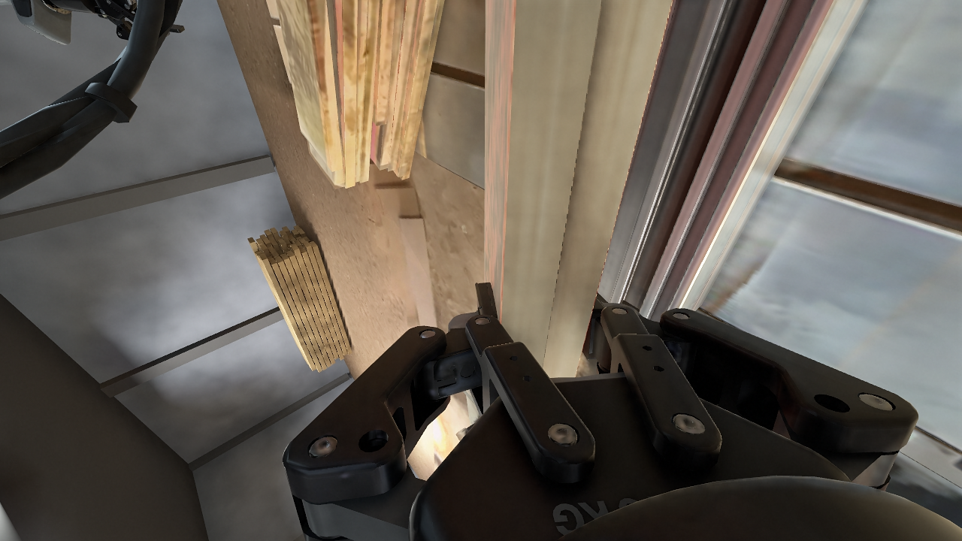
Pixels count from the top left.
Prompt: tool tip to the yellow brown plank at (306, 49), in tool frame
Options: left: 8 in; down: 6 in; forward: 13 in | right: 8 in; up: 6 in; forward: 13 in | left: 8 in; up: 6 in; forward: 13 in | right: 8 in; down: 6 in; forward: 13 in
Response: left: 8 in; up: 6 in; forward: 13 in

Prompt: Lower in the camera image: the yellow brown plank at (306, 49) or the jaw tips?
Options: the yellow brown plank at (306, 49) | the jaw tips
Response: the jaw tips

